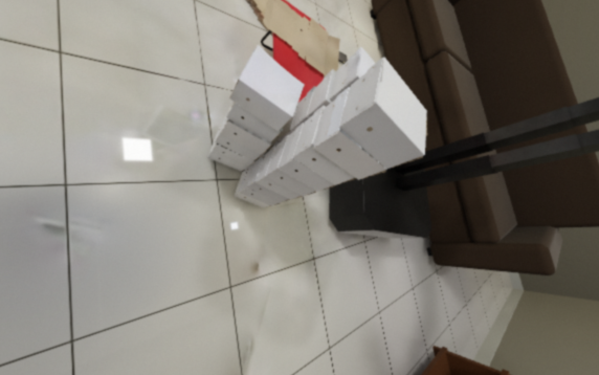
1. Could you estimate how far the point at column 241, row 140 is from the camera?
Approximately 59.2 cm.
2. For this image, determine the depth of the point at column 187, row 128.
72.4 cm, roughly.
3. If you measured straight from the point at column 102, row 290 to the point at column 555, row 174 with a ruler, what would you get?
They're about 253.3 cm apart.
